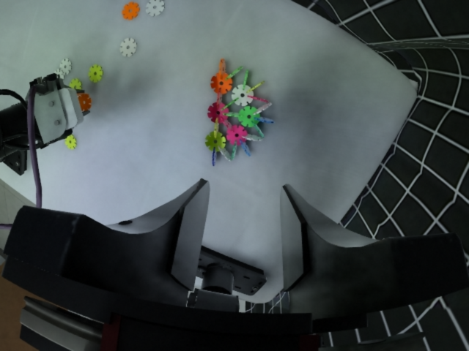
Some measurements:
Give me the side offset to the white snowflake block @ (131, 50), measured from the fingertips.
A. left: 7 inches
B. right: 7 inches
A

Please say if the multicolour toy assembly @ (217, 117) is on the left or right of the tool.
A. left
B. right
A

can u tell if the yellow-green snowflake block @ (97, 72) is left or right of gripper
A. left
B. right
A

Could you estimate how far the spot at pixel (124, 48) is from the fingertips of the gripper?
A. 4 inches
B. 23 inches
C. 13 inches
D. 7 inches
C

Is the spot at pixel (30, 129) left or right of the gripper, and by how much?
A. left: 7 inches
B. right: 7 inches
A

